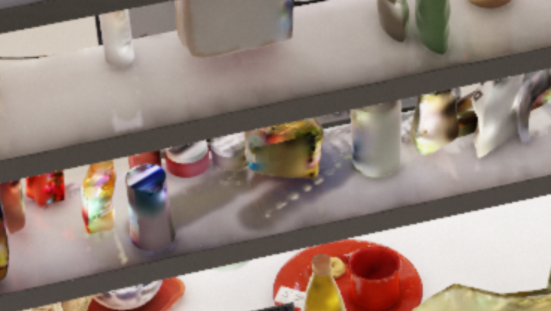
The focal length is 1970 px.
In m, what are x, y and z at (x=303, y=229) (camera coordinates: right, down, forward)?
(0.041, 0.107, 2.863)

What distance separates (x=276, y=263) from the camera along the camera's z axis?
3.524 meters

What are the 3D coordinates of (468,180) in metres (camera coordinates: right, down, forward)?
(0.286, 0.037, 2.926)

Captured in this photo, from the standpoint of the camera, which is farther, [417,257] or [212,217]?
[417,257]

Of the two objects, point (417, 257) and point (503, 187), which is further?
point (417, 257)

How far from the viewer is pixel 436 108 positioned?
2.895 meters

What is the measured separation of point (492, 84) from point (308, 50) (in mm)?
294

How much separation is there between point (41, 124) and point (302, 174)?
0.435 metres

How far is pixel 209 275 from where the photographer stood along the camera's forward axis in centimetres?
350.8

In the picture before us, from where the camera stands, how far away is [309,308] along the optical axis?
3167mm

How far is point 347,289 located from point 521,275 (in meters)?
0.309

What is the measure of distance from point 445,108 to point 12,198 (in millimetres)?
645

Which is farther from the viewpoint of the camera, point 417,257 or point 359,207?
point 417,257

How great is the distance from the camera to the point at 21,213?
9.264ft

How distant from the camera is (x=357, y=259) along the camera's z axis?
342.5cm

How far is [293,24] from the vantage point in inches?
111.89

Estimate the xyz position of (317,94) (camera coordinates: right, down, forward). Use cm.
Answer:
(5.8, -8.3, 271.4)

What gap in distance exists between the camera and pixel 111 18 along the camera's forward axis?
2.729 m

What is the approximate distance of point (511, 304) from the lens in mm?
3093

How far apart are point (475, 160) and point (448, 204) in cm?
9.3

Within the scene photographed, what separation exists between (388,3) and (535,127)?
0.379 metres
